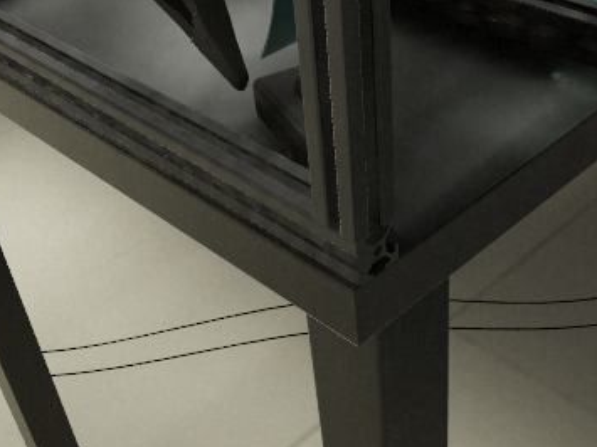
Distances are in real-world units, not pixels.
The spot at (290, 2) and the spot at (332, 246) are 87 mm apart.
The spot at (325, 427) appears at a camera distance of 497 mm.
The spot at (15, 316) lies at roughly 1040 mm from the camera.
